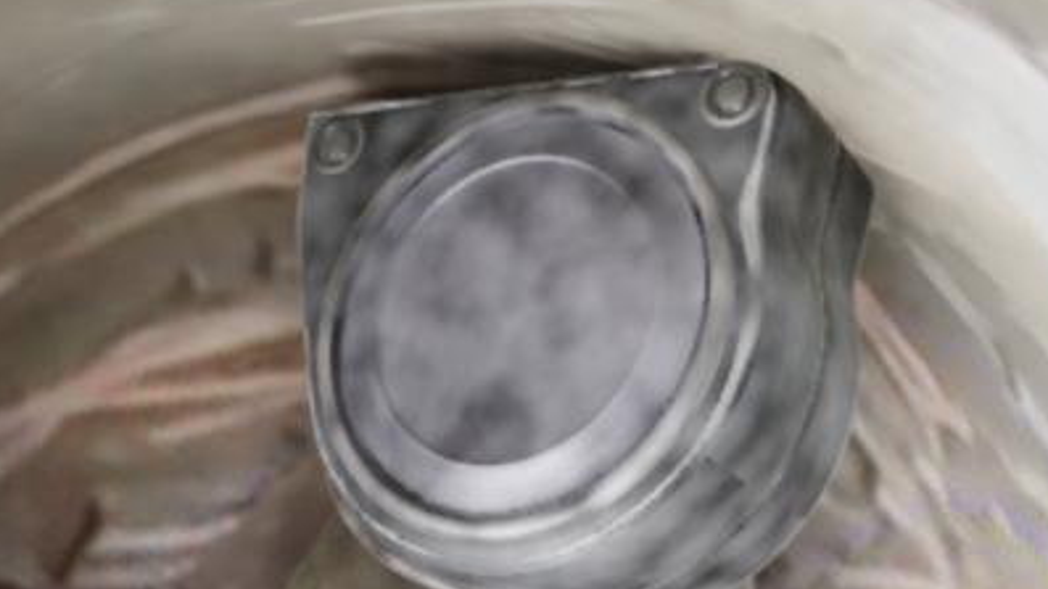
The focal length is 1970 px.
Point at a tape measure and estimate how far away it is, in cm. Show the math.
Pixel: (603, 244)
Edge pixels: (308, 386), (857, 322)
Size in pixels = √((857 - 308)² + (386 - 322)²) = 553 px
Actual size ≈ 6.9 cm
Distance from the camera = focal length × actual size / size in pixels = 1970 × 6.9 / 553 = 24.6 cm
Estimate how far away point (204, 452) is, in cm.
29.8
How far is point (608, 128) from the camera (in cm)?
24.0
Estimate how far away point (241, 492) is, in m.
0.299
